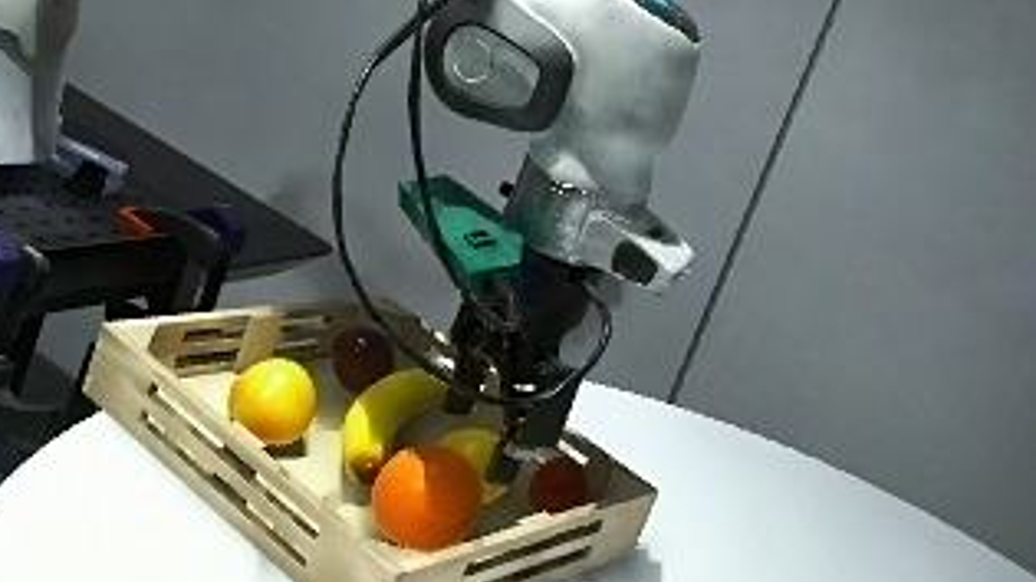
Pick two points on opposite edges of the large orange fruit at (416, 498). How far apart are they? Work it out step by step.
Physical size ≈ 7.2 cm
Opposite edges: (371, 498), (482, 498)
Apparent size = 482 − 371 = 111 px
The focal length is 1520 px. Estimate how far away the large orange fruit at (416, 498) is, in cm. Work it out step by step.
Distance = focal length × physical size ÷ apparent size = 1520 × 7.2 ÷ 111 = 98.6 cm
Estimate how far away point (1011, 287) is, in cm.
181.0
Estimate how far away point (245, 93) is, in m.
2.340
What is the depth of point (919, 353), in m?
1.864
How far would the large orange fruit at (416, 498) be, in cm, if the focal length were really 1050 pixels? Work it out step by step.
Distance = focal length × physical size ÷ apparent size = 1050 × 7.2 ÷ 111 = 68.1 cm
